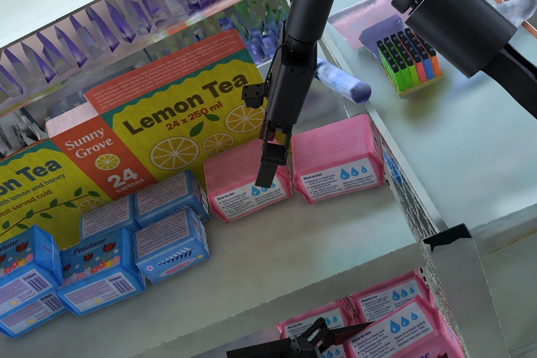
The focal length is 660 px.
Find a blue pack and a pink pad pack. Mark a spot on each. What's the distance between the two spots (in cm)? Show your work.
Blue pack: at (176, 233), depth ≈ 110.5 cm
Pink pad pack: at (360, 166), depth ≈ 103.9 cm
Difference across the image ≈ 31.6 cm
Depth difference = 110.5 - 103.9 = 6.6 cm
Total distance = √(difference across the image² + depth difference²) = √(31.6² + 6.6²) = 32.3 cm
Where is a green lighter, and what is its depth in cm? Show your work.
Position in the image: (409, 60)
Edges: (407, 54), (416, 85)
Size in the image = √((416 - 407)² + (85 - 54)²) = 32 px
Real size ≈ 5.5 cm
Depth = focal length · real size / size in the image = 660 · 5.5 / 32 = 113.4 cm
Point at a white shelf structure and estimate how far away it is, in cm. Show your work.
Position in the image: (456, 272)
Edges: (447, 305), (489, 289)
Size in the image = √((489 - 447)² + (305 - 289)²) = 45 px
Real size ≈ 6.2 cm
Depth = focal length · real size / size in the image = 660 · 6.2 / 45 = 90.9 cm
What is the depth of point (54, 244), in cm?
116.1
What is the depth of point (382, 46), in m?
1.129
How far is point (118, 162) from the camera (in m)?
1.154
